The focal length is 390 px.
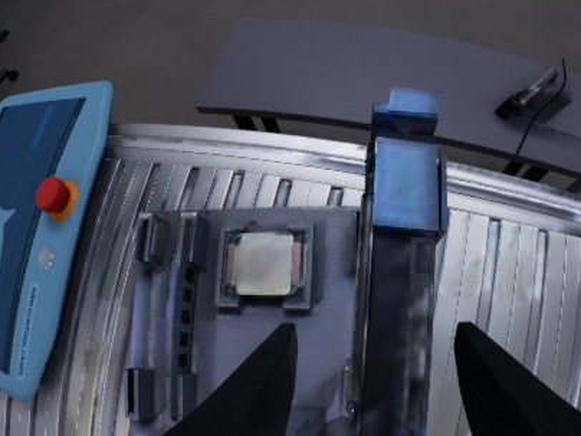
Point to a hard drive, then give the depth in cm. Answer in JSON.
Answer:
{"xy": [413, 236], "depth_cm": 10.2}

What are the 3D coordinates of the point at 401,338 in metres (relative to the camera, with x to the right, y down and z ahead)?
(0.029, 0.031, 0.094)

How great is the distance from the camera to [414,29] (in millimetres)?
1150

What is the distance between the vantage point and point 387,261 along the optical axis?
0.101m

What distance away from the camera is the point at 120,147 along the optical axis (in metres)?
0.341

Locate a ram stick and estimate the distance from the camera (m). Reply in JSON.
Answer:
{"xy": [183, 279], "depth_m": 0.252}

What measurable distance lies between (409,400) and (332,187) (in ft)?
0.698

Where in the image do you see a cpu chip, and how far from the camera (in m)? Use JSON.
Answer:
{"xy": [245, 262], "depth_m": 0.259}

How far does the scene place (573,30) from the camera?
1069 millimetres

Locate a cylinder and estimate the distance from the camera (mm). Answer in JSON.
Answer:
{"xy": [531, 88], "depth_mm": 579}

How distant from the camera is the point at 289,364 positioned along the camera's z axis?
0.100m

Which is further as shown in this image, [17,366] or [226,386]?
[17,366]

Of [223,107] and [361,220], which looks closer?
[361,220]

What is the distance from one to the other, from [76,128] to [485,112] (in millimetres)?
621

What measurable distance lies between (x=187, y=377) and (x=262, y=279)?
3.31 inches

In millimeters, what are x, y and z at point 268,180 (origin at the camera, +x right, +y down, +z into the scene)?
(-17, -29, 298)

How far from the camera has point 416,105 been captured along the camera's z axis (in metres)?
0.107

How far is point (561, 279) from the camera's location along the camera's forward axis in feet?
0.757

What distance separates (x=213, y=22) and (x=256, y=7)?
0.165m

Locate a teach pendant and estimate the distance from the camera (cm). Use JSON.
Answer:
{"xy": [58, 167], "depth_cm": 31.1}

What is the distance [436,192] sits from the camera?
10.1cm
